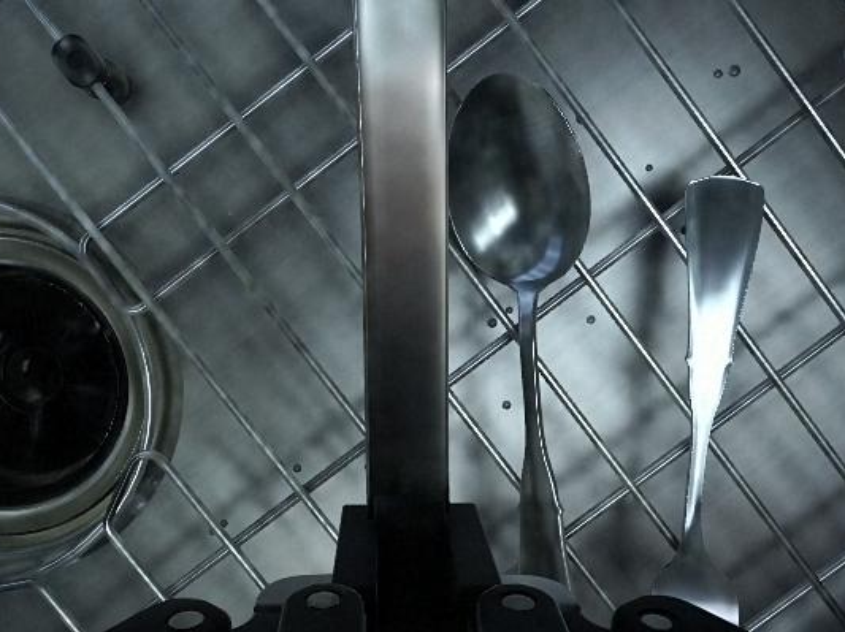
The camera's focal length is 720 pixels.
Looking at the image, does the sink grid located at column 80, row 70 sit to the right of the end effector? Write 1 for yes and 0 for no. 0
Horizontal and vertical move so the jaws point at the silver utensil located at column 712, row 287, in cm? Right 9.2 centimeters; up 4.9 centimeters.
What horizontal-and-vertical displacement aligns the gripper with the silver spoon located at column 522, row 187, in cm? Right 3.6 centimeters; up 7.9 centimeters.
In the tool frame, what's the up/down move from the current aim to the sink grid located at column 80, row 70, in cm? Up 11.2 centimeters.
Question for the scene: gripper goes 16 centimeters ahead in its facing direction — is the sink grid located at column 80, row 70 still beyond it? Write 1 for yes and 0 for no. 0
How far forward until the jaws are level with the silver utensil located at column 712, row 287, in cm? 7.0 centimeters.
